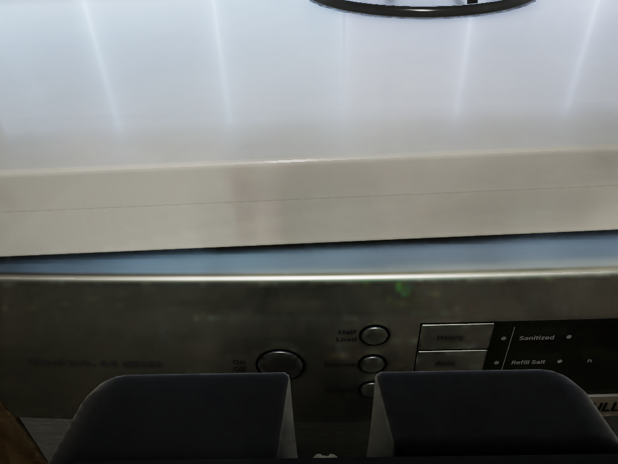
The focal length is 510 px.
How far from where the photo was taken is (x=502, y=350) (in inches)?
8.76

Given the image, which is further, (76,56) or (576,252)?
(76,56)

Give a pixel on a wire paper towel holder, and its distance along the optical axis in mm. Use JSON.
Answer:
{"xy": [395, 11], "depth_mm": 306}

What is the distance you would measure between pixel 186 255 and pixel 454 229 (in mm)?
108

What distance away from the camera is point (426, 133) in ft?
0.625

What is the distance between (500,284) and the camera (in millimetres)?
200

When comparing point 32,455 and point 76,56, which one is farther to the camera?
point 32,455

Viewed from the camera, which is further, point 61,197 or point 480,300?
point 480,300

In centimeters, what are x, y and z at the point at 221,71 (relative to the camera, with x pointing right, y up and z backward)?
(-4.2, 7.7, -24.8)

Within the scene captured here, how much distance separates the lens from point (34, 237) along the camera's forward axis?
0.195 m

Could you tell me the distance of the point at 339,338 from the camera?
8.62 inches

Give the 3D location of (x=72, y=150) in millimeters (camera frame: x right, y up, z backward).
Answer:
(-87, 30, -189)

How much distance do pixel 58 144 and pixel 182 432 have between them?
17.8 cm

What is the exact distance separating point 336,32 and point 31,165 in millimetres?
181

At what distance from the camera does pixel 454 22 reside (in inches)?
11.80

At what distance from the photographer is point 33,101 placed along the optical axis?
0.226 metres

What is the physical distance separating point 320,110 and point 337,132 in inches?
0.83

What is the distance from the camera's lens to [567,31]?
0.280m
